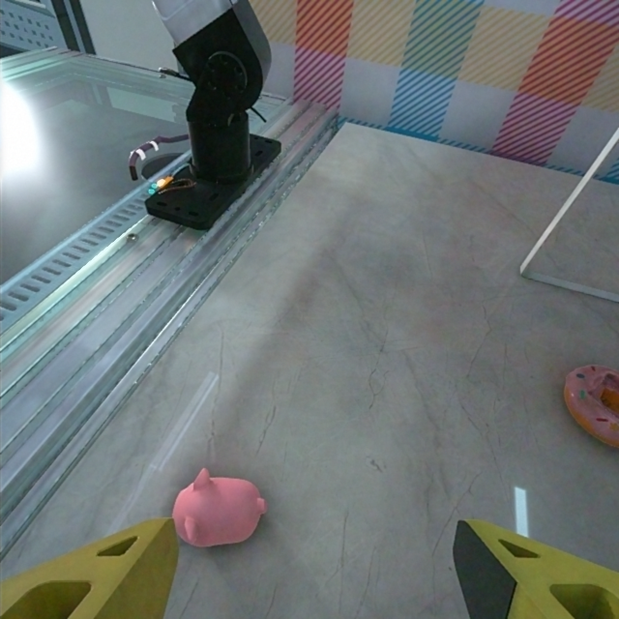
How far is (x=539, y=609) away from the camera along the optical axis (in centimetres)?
5.6

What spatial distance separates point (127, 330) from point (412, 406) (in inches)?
8.98

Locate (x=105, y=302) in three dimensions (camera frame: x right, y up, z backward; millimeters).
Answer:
(-172, 6, -301)

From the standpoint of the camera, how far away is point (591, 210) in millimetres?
456

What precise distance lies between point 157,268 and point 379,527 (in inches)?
10.57

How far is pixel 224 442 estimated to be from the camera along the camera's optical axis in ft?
0.736

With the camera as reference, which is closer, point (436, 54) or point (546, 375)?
point (546, 375)

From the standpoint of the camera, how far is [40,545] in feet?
0.597

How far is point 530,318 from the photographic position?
0.319m

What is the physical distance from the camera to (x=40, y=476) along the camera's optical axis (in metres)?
0.221

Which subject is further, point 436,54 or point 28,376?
point 436,54

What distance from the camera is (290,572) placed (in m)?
0.183

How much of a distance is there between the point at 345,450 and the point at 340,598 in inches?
2.91

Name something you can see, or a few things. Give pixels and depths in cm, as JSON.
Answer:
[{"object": "pink plastic toy", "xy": [234, 521], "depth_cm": 17.4}]

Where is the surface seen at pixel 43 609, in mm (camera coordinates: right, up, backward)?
(-47, -53, -62)

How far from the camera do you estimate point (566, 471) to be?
0.754 feet

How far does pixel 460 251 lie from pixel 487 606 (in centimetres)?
35.0

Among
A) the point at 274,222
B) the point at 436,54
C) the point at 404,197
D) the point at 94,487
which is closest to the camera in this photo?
the point at 94,487
